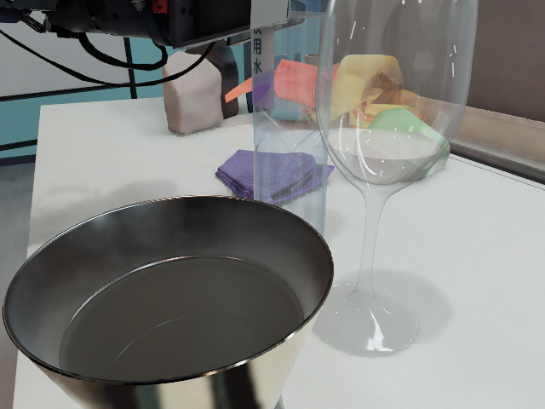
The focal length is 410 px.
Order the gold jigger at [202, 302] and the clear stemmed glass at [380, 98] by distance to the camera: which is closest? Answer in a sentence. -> In this photo, of the gold jigger at [202, 302] and the clear stemmed glass at [380, 98], the one closer to the camera is the gold jigger.
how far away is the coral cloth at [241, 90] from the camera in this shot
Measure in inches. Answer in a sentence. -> The coral cloth at [241, 90] sits 29.9 in from the camera.
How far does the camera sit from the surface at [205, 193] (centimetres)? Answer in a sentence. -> In camera coordinates, the surface at [205, 193] has a depth of 47.1 cm.
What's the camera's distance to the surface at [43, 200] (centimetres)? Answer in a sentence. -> Relative to the camera, the surface at [43, 200] sits at a depth of 45.2 cm.
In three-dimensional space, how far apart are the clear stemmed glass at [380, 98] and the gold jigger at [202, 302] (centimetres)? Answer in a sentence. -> The direct distance between the clear stemmed glass at [380, 98] and the gold jigger at [202, 302] works out to 14.1 cm.
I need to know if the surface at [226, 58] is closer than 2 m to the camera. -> yes
